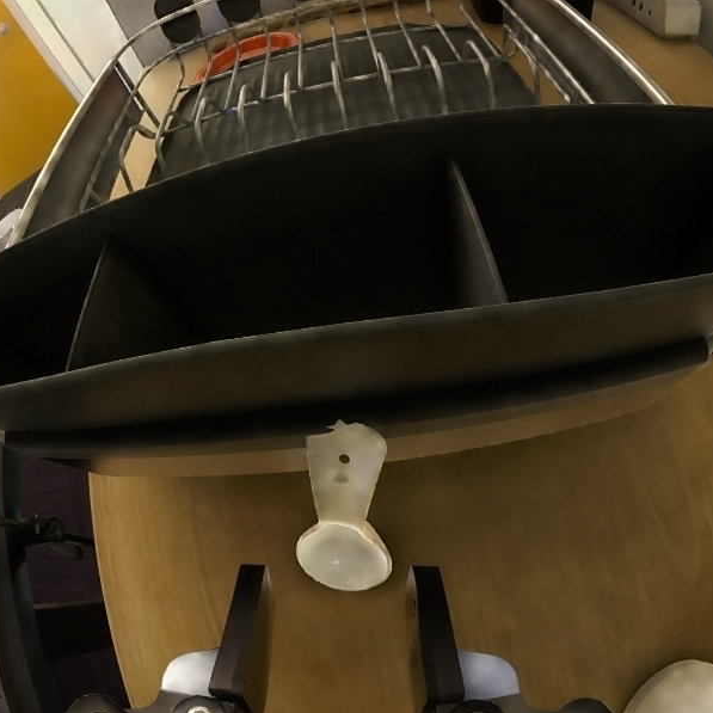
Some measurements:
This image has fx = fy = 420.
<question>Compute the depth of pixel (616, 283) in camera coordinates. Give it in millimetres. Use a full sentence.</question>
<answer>Pixel (616, 283) lies at roughly 139 millimetres from the camera.</answer>
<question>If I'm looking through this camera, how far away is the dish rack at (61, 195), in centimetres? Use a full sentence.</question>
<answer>The depth of the dish rack at (61, 195) is 19.7 centimetres.</answer>
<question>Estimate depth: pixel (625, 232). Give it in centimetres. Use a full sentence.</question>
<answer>The camera is separated from pixel (625, 232) by 11.4 centimetres.</answer>
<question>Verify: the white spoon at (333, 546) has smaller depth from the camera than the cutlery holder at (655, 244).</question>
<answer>no</answer>
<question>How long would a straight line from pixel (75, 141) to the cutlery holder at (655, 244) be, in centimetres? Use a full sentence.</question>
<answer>The direct distance between pixel (75, 141) and the cutlery holder at (655, 244) works out to 32.5 centimetres.</answer>
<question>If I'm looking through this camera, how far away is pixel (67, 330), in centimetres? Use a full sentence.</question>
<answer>The z-distance from the camera to pixel (67, 330) is 14.0 centimetres.</answer>
